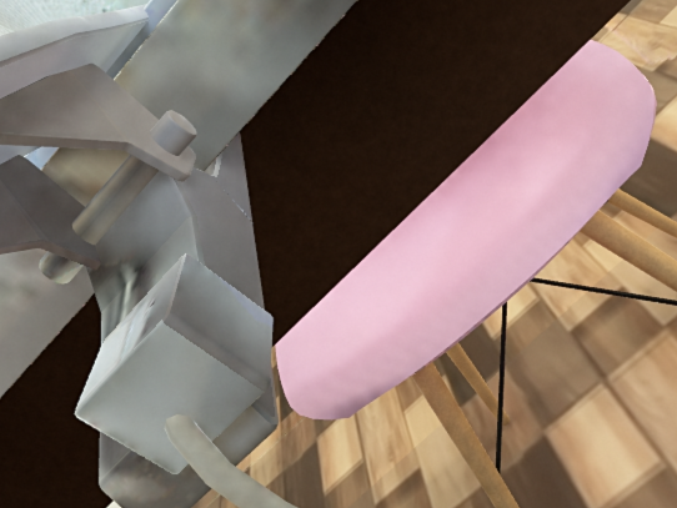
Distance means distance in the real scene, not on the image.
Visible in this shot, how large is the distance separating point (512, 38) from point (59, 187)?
0.442 feet

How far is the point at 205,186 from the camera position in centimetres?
10.5

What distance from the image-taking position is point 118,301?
97 mm

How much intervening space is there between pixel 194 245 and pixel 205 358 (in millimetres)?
25

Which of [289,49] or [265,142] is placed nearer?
[289,49]

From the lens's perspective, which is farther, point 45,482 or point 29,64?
point 45,482

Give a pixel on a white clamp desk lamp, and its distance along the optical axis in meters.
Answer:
(206, 356), 0.067 meters

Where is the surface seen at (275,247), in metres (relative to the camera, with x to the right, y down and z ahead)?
(-0.019, -0.002, 0.223)

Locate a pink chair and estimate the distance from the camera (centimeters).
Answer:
(523, 165), 75.9 centimeters

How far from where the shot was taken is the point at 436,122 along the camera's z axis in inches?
8.23

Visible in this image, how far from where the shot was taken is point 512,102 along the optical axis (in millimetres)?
208

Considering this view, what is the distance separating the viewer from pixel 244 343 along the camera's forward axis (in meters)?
0.071

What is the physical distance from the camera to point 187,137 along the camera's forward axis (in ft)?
0.328

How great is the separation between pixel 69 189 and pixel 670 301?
0.724 m

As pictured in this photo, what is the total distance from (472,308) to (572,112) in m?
0.219

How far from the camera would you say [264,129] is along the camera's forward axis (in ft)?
0.680

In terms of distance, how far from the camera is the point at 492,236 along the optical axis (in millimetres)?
699

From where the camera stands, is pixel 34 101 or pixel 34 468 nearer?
pixel 34 101

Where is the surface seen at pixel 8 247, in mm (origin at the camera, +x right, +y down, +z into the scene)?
(-40, -1, 91)
